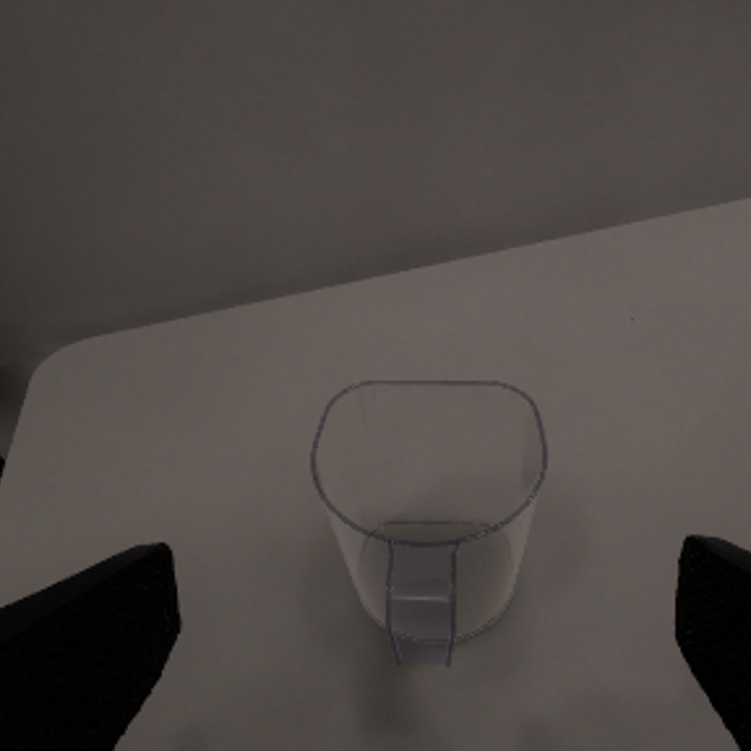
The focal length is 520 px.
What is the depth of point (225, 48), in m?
0.266
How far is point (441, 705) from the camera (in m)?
0.175
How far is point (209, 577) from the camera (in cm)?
21.0
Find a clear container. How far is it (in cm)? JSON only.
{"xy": [434, 574], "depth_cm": 12.7}
